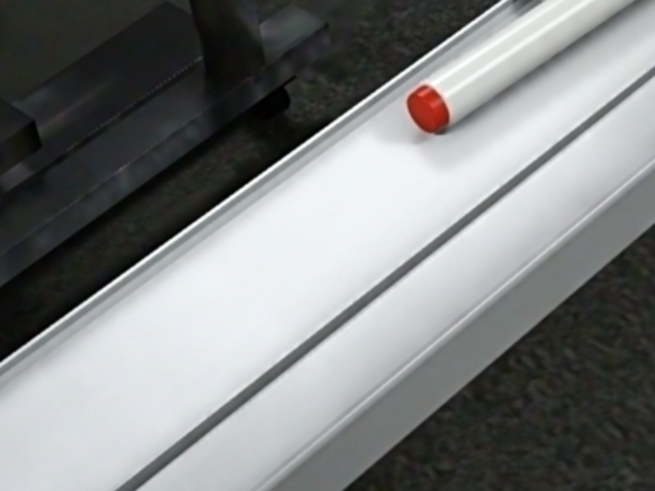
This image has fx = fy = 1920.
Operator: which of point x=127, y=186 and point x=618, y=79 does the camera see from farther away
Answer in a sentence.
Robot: Point x=127, y=186 is deeper.
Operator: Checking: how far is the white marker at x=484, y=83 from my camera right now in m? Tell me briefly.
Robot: About 0.55 m.
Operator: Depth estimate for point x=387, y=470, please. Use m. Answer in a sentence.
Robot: Point x=387, y=470 sits about 1.31 m away.
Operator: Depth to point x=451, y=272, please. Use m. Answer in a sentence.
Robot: That's 0.48 m.
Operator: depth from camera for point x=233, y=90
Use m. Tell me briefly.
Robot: Somewhere near 1.47 m.
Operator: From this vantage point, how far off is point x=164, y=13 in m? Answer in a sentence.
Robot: Its depth is about 1.59 m.
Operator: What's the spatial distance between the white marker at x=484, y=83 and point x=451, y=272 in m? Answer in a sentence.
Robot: It comes to 0.09 m.
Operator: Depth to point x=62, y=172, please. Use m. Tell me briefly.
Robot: Somewhere near 1.42 m.
